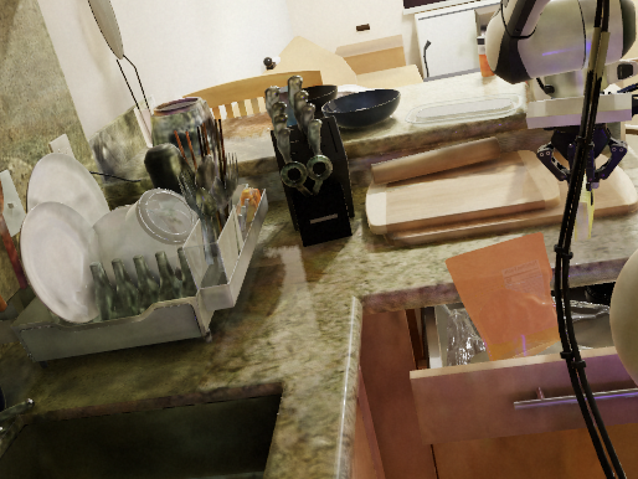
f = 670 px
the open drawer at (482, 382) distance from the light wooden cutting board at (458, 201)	0.424 m.
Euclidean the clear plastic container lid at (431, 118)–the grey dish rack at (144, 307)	0.744 m.
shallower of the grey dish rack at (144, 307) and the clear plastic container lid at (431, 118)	The grey dish rack.
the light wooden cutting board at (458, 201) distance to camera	1.245 m.
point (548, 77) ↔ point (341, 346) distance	0.485 m.
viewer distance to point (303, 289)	1.136 m.
